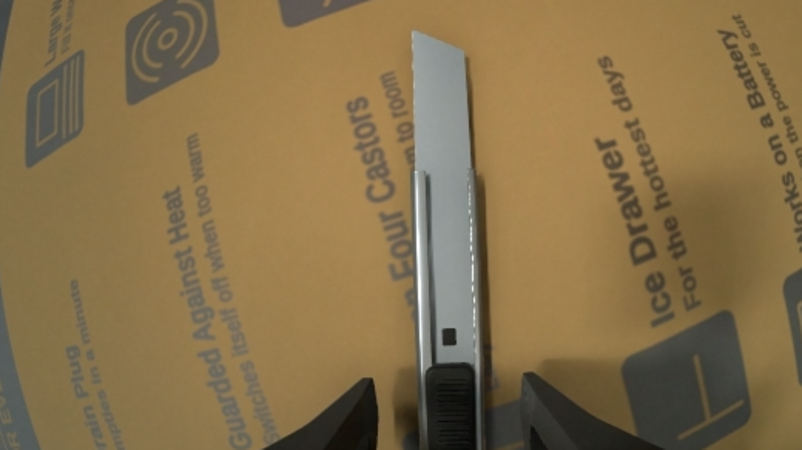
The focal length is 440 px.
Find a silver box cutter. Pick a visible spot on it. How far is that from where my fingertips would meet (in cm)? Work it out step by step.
Where the fingertips would meet: at (448, 393), depth ≈ 10.9 cm
Silver box cutter: at (441, 392), depth ≈ 11.1 cm
Forward = object depth − fingertip depth = 11.1 − 10.9 = 0.2 cm
Right of the fingertips ≈ -0.2 cm
Down from the fingertips ≈ 0.0 cm
Straight-line distance = √(forward² + right² + down²) = √(0.2² + (-0.2)² + 0.0²) = 0.3 cm
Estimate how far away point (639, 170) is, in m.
0.126
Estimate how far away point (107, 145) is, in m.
0.135
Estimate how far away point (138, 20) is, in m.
0.142
